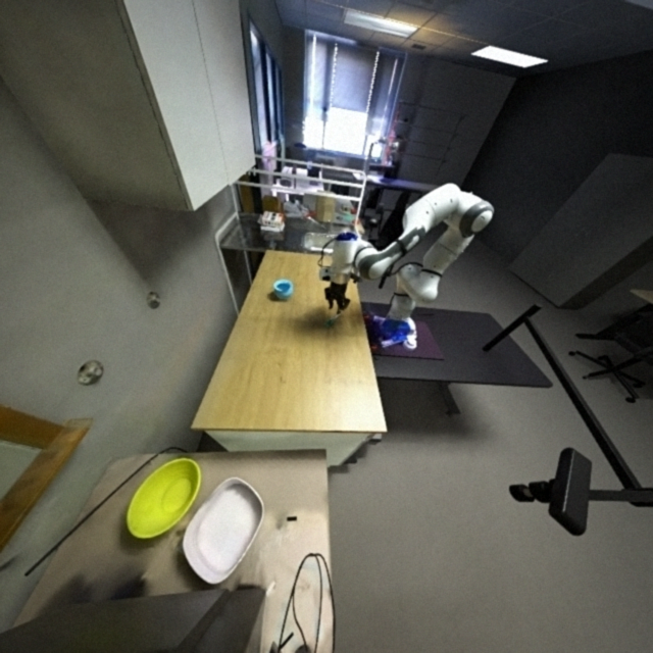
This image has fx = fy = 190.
[request] Tell me how far into the scene the yellow bowl at pixel 167,493 sits, measured from the camera. Answer in a sentence.
[reply] Relative to the camera, the yellow bowl at pixel 167,493 sits at a depth of 0.635 m.
[request] Depth to the white bowl at pixel 234,501, please. Answer in a sentence.
[reply] From where the picture was taken, the white bowl at pixel 234,501 is about 0.638 m away.
[request] Compute the depth of the surface at 13,410 in camera coordinates. Answer in a sentence.
[reply] The scene depth at the surface at 13,410 is 0.445 m.
[request] Give me the depth of the surface at 207,24. Answer in a sentence.
[reply] The estimated depth of the surface at 207,24 from the camera is 0.642 m.
[request] Camera distance of the surface at 341,585? Answer in a sentence.
[reply] The surface at 341,585 has a depth from the camera of 0.993 m.
